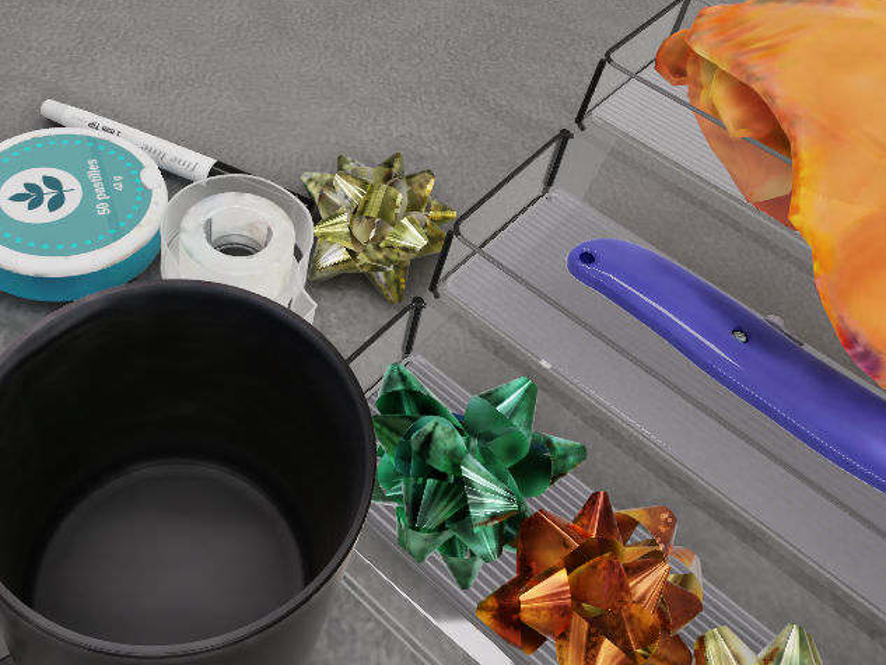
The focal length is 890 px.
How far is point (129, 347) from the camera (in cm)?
21.5
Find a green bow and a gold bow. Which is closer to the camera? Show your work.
Green bow: pixel (449, 465), depth: about 24.8 cm
Gold bow: pixel (384, 209), depth: about 33.9 cm
Comparison: 24.8 < 33.9
Closer: green bow
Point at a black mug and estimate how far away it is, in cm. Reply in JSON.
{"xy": [207, 550], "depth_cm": 23.3}
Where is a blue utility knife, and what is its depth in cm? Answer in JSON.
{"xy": [858, 431], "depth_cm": 26.5}
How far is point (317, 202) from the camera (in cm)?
35.5
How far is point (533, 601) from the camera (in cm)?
23.3
